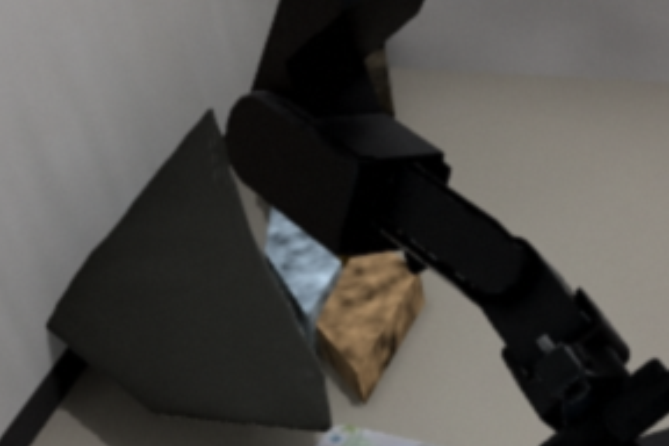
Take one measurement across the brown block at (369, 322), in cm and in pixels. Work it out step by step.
Real size ≈ 15.9 cm
Edges: (327, 298), (401, 341)
Size in the image = √((401 - 327)² + (341 - 298)²) = 86 px
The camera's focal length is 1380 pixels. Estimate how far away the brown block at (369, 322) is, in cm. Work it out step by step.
Depth = focal length · real size / size in the image = 1380 · 15.9 / 86 = 255.1 cm
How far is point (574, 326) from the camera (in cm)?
96.6
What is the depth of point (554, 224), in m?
2.75
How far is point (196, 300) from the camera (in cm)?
244.9
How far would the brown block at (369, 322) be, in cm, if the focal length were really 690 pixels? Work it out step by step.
Depth = focal length · real size / size in the image = 690 · 15.9 / 86 = 127.6 cm
